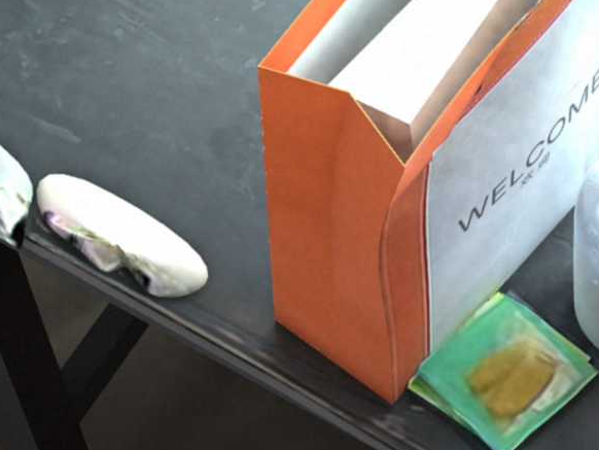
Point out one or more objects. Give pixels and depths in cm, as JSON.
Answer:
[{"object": "pale rounded wedge", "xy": [1, 200], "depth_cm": 182.0}, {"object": "green sachet", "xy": [502, 365], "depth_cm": 173.7}]

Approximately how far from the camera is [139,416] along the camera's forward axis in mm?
2617

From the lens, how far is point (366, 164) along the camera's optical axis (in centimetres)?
151.8

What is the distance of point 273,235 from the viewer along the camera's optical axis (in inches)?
65.83

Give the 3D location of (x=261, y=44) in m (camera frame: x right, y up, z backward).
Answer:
(-0.024, 0.114, -1.866)

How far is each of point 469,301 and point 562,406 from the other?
0.082 meters

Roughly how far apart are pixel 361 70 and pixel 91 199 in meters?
0.330

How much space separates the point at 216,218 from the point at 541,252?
7.90 inches

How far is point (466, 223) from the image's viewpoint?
163.5 cm

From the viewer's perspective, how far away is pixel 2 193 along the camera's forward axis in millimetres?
1821

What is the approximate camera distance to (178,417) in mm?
2613

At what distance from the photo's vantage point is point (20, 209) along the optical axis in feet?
5.964

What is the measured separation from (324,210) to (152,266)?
0.207m

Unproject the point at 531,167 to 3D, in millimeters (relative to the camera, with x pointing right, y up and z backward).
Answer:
(131, 33, -1663)

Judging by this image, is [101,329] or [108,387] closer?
[101,329]

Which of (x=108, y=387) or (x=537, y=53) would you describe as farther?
(x=108, y=387)

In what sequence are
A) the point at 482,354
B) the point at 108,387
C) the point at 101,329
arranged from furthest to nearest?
the point at 108,387
the point at 101,329
the point at 482,354

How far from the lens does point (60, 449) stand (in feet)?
7.928
